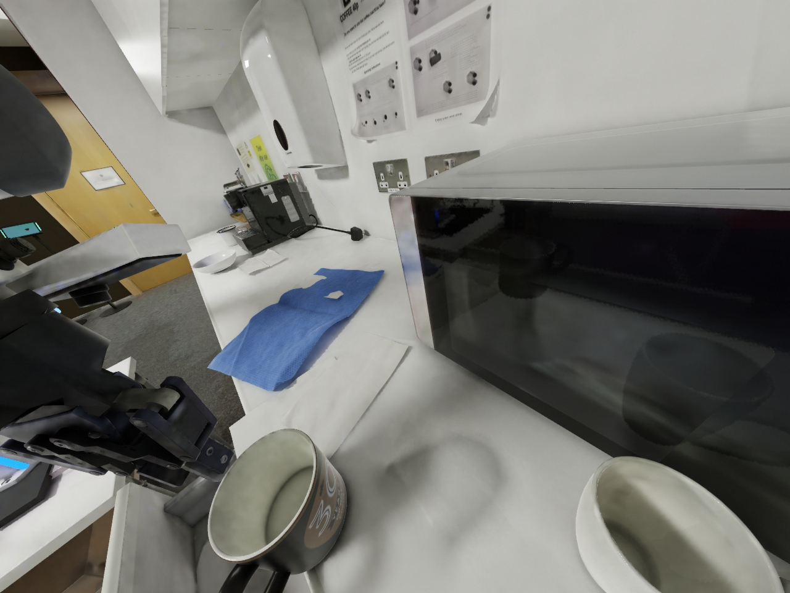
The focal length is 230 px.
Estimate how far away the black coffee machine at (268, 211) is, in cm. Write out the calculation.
Physical span: about 27.2 cm
Edges: (246, 220), (303, 199)
Apparent span = sqrt((303 - 246)^2 + (220 - 199)^2) = 61 px
Distance = focal length * physical span / apparent span = 230 * 27.2 / 61 = 102.6 cm
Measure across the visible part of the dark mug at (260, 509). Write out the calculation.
Physical span: about 11.4 cm
Edges: (227, 470), (309, 569)
Apparent span = sqrt((309 - 227)^2 + (569 - 470)^2) = 129 px
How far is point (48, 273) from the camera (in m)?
0.132
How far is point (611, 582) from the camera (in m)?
0.144
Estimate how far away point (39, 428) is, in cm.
13.4
